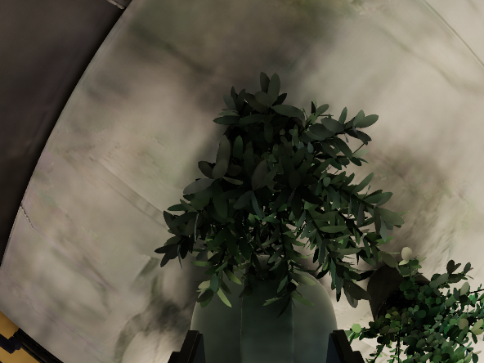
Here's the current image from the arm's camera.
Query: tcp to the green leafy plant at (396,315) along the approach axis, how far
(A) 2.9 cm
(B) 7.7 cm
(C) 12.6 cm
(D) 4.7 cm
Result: B
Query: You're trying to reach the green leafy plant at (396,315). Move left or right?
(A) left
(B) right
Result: B
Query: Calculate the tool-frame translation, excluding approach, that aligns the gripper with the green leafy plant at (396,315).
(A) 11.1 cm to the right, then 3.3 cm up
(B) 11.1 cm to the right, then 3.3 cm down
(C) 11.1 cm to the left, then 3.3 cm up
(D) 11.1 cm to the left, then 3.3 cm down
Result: B
